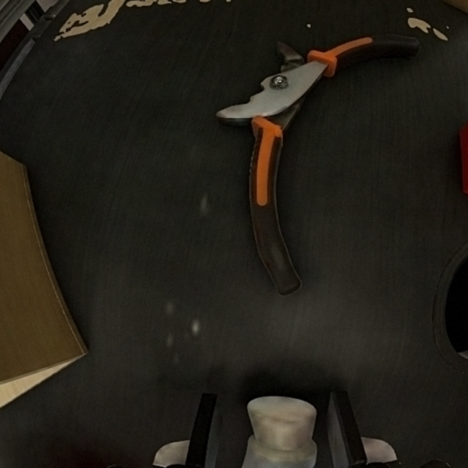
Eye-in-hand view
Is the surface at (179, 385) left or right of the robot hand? Left
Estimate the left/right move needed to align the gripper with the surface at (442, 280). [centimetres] 9.5 cm right
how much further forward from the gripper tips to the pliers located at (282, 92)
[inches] 2.9 in
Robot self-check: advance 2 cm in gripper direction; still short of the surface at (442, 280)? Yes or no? Yes
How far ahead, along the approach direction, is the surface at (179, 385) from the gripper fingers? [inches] 0.5 in
